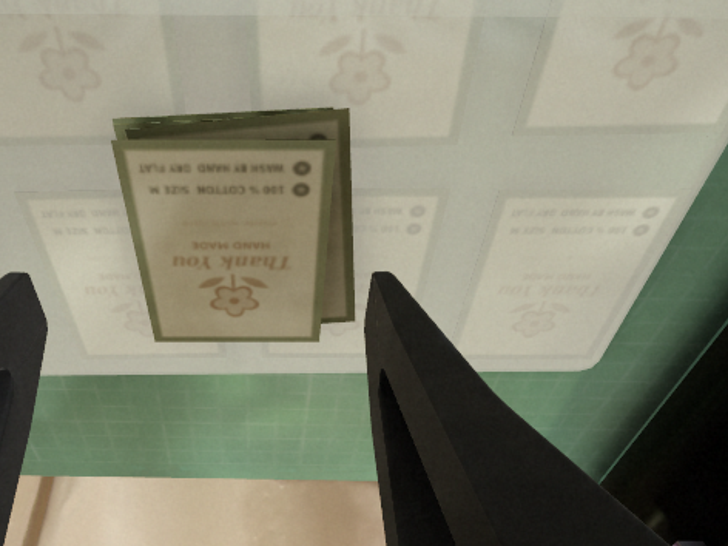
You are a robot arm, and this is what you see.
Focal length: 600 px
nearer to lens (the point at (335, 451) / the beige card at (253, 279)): the beige card at (253, 279)
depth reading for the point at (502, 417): 2.6 inches
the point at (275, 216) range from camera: 5.0 inches
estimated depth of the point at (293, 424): 8.4 inches
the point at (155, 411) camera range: 7.9 inches
